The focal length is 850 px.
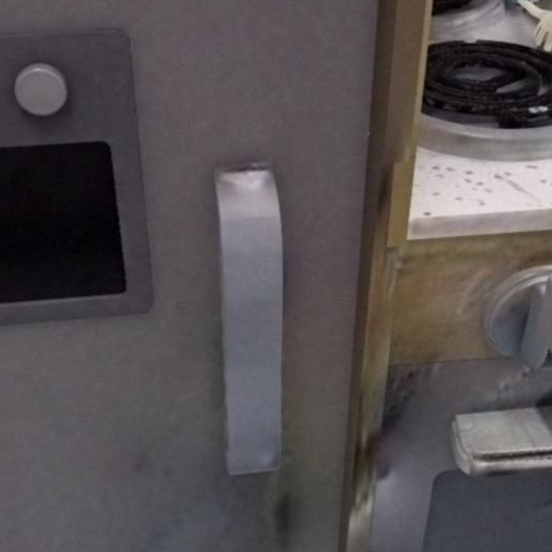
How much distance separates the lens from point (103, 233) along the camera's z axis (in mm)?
435

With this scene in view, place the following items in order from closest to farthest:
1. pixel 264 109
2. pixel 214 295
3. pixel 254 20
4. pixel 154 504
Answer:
pixel 254 20 < pixel 264 109 < pixel 214 295 < pixel 154 504

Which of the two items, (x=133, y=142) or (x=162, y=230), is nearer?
(x=133, y=142)

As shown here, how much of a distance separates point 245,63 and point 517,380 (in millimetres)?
230

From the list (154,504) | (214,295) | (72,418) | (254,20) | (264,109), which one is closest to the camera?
(254,20)

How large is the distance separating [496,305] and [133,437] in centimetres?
20.1

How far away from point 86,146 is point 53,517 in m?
0.22

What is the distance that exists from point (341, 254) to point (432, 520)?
0.718ft

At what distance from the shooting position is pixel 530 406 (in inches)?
18.50

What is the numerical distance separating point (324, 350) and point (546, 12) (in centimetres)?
27.6

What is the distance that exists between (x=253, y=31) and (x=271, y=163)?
0.06 metres

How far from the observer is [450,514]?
0.54 m

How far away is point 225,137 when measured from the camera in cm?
36.0

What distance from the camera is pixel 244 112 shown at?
1.161 feet

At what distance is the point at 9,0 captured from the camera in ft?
1.02

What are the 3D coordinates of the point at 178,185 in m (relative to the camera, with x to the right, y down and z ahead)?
(-0.043, -0.040, 0.370)

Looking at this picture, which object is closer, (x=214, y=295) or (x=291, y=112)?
(x=291, y=112)

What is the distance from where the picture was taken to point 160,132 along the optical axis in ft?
1.16

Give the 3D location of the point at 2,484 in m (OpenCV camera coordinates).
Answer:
(-0.149, 0.114, 0.465)

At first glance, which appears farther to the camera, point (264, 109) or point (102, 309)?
point (102, 309)

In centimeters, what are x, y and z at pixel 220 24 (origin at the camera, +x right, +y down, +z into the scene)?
(-2.2, -9.9, 33.0)

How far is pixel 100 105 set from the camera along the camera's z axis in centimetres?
33.9

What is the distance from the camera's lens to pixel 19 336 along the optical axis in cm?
40.7
